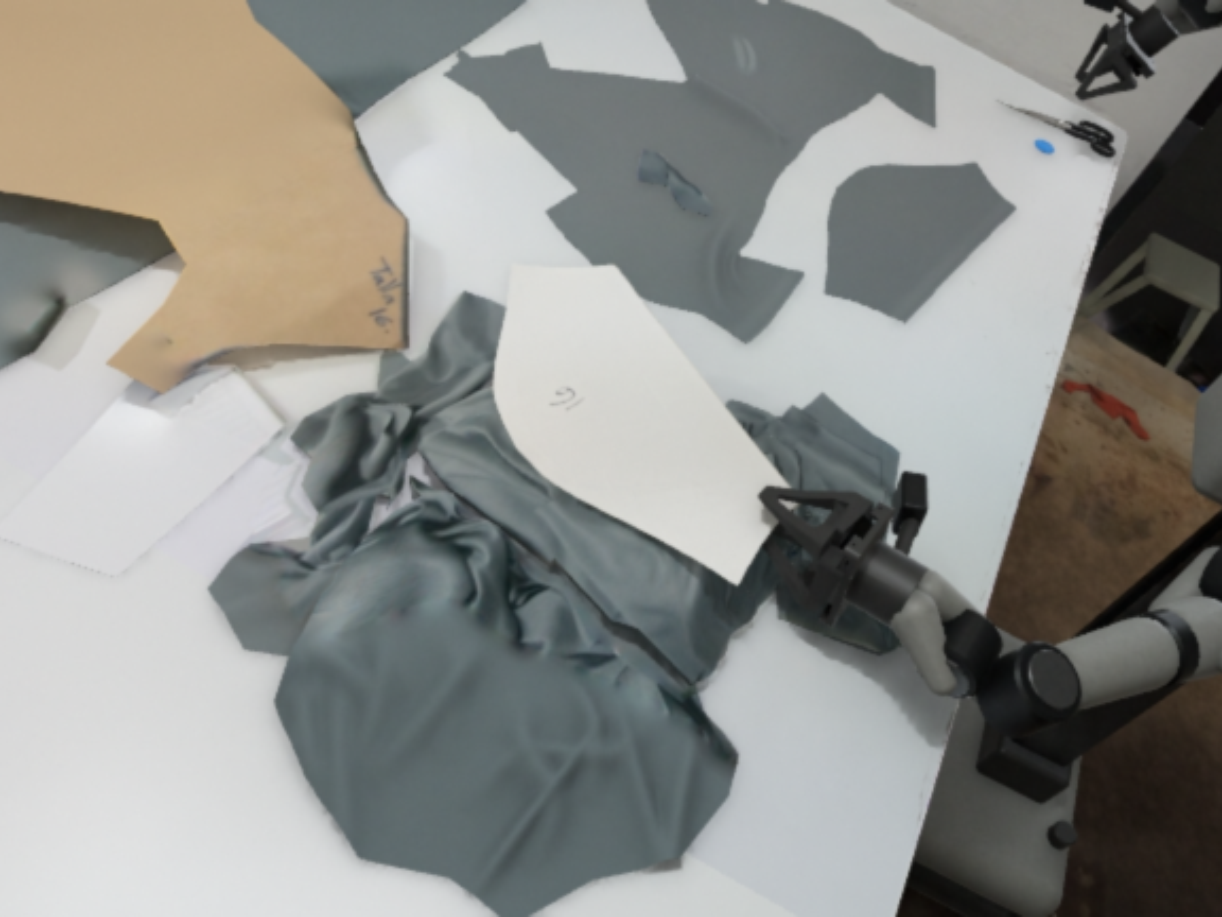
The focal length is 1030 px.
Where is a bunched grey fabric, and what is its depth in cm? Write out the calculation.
Location: (567, 746)
Edges: (316, 603), (653, 864)
Span in pixels = sqrt((653 - 316)^2 + (864 - 603)^2) = 426 px
Real span: about 31.1 cm
Distance = focal length * real span / span in pixels = 1030 * 31.1 / 426 = 75.2 cm
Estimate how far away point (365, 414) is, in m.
0.87
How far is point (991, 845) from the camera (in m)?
1.61
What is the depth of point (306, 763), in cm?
68.7
